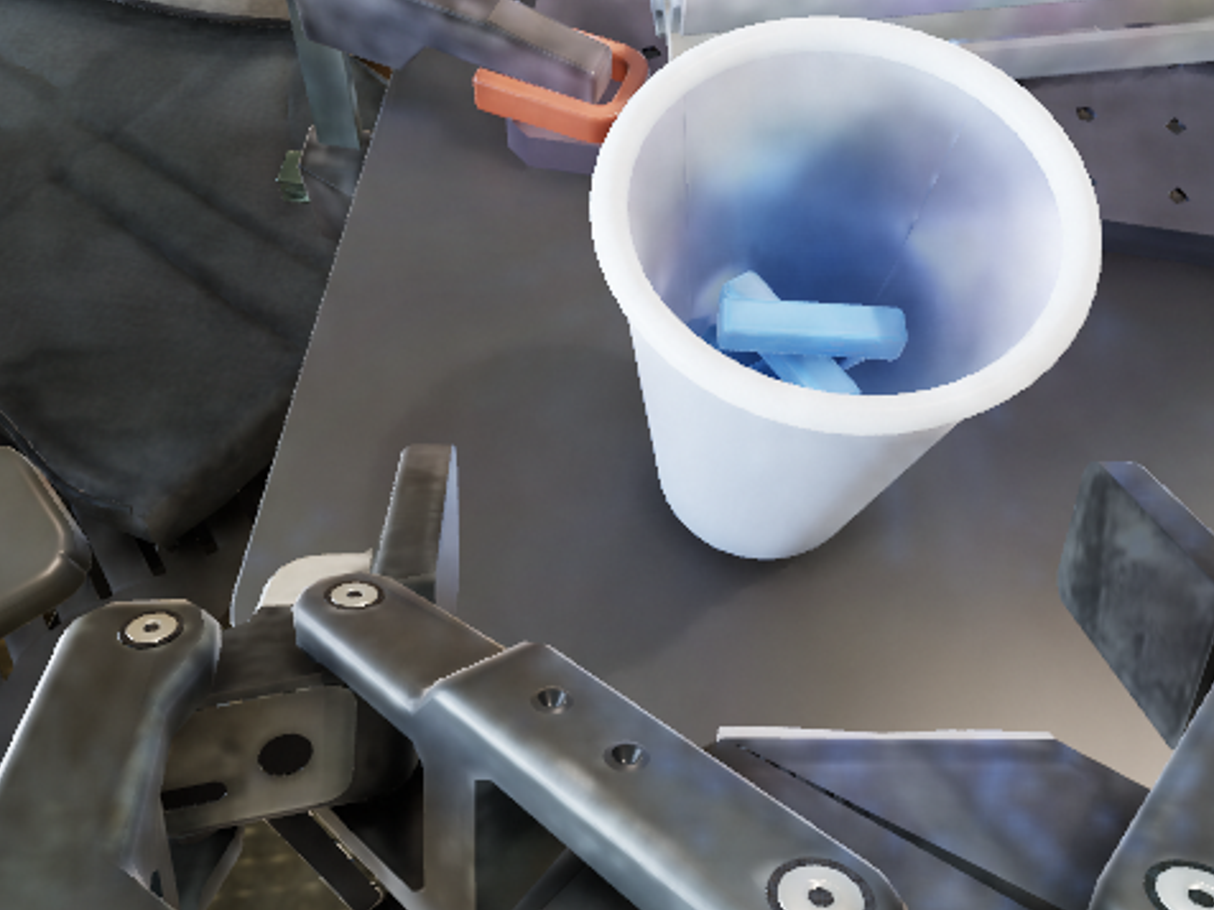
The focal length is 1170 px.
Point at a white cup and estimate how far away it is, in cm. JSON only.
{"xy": [825, 146], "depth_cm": 24.3}
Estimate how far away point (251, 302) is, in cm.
57.9
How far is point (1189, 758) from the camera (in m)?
0.090
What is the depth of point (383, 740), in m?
0.118
